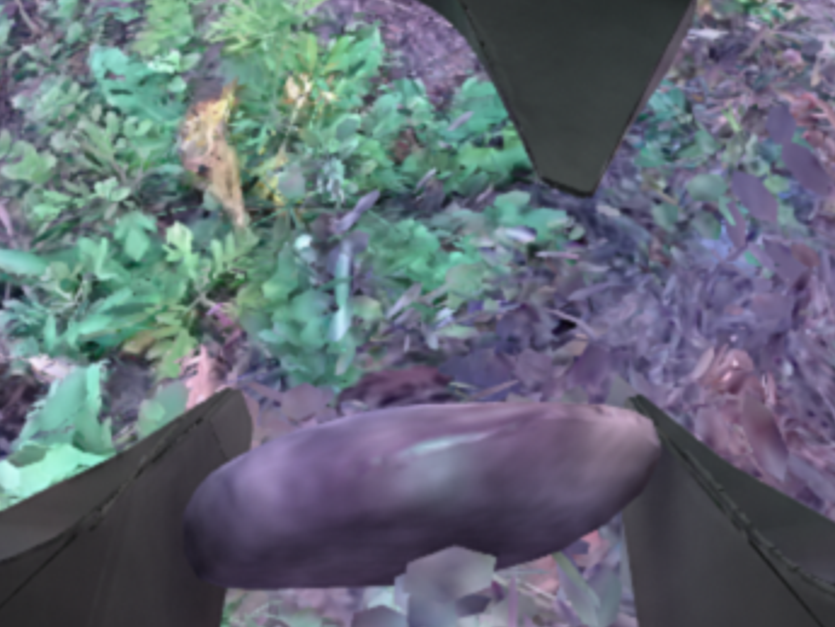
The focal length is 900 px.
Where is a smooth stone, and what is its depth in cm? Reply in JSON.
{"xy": [415, 473], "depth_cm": 9.6}
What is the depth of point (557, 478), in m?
0.107
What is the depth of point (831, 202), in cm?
46.3
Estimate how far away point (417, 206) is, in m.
0.426
